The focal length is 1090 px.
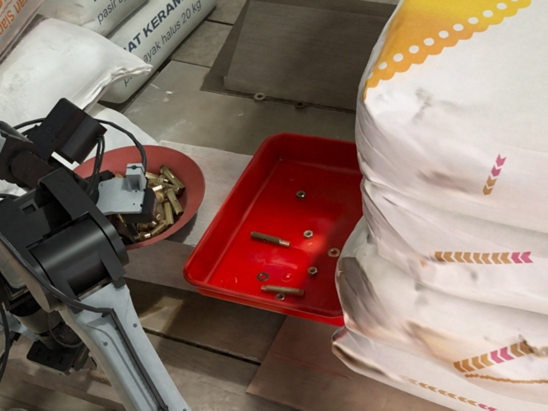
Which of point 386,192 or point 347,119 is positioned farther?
point 347,119

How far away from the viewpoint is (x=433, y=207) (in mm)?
1161

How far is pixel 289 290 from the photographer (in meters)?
1.439

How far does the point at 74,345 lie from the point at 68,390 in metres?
0.197

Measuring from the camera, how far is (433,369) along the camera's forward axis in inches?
52.28

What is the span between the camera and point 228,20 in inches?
84.65

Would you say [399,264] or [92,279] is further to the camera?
[399,264]

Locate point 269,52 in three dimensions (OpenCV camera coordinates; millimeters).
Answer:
(-9, -285, 2042)

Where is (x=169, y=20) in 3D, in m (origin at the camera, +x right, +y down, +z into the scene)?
(-0.193, -0.341, 2.012)

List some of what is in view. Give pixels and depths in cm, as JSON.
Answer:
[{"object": "bolt", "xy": [274, 289], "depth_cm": 144.5}]

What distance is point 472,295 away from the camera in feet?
3.853

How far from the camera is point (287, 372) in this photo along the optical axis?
1479 millimetres

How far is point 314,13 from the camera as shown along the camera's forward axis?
2.121m

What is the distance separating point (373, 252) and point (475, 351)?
0.531 feet

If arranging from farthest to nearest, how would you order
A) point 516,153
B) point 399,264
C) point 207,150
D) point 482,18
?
1. point 207,150
2. point 399,264
3. point 482,18
4. point 516,153

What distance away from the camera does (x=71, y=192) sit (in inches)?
42.58

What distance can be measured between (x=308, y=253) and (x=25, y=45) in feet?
1.810

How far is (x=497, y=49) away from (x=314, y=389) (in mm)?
565
